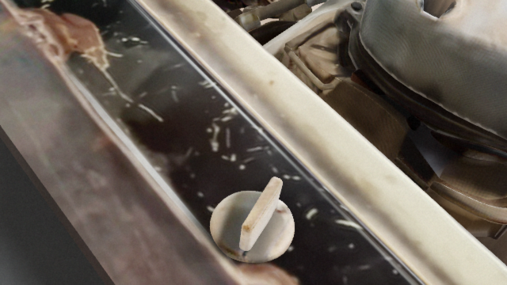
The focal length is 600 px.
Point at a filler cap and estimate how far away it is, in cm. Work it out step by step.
Location: (267, 235)
Opposite edges: (215, 242), (289, 211)
Size in pixels = √((289 - 215)² + (242 - 211)²) = 80 px
Real size ≈ 2.9 cm
Distance from the camera = focal length × real size / size in pixels = 600 × 2.9 / 80 = 21.8 cm
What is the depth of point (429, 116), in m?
0.418
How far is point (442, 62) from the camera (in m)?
0.387
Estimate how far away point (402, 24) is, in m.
0.393
